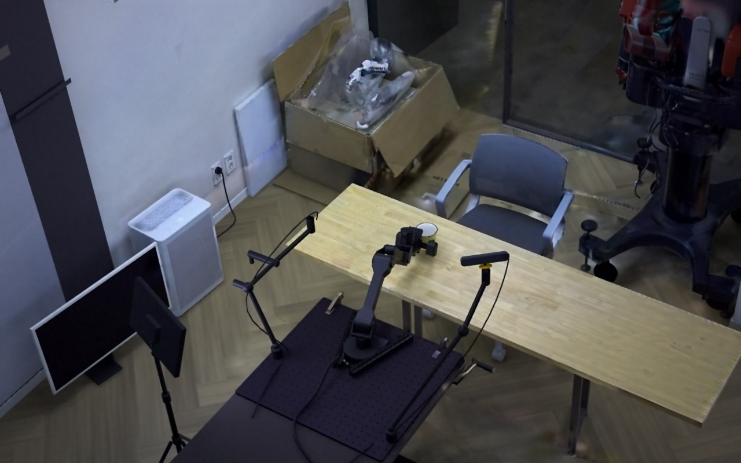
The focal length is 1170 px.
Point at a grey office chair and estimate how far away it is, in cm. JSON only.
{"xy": [503, 171], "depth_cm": 549.5}
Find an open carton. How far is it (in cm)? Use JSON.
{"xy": [375, 91], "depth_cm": 627.2}
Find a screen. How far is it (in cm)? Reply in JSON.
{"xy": [69, 354], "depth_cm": 526.2}
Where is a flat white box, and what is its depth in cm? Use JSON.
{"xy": [270, 144], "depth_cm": 651.2}
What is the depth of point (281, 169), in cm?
669.1
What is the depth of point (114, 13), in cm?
517.6
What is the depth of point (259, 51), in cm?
620.6
